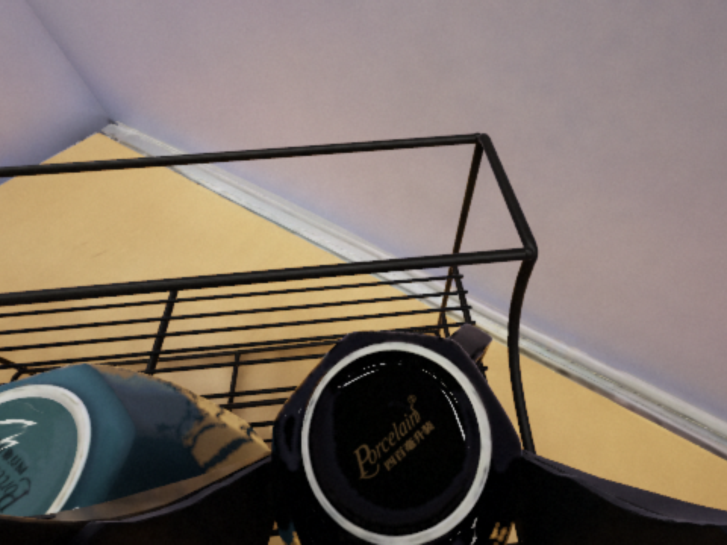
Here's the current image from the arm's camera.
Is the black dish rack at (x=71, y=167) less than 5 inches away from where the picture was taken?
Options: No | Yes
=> No
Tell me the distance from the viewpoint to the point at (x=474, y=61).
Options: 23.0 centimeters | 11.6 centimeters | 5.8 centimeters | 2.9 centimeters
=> 23.0 centimeters
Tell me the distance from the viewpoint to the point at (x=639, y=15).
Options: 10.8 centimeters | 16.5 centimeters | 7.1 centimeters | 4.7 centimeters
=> 16.5 centimeters
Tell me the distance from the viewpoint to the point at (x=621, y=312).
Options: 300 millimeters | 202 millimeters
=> 300 millimeters
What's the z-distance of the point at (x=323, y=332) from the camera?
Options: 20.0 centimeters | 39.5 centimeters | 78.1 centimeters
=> 39.5 centimeters
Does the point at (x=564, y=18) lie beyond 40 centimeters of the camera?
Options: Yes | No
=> No
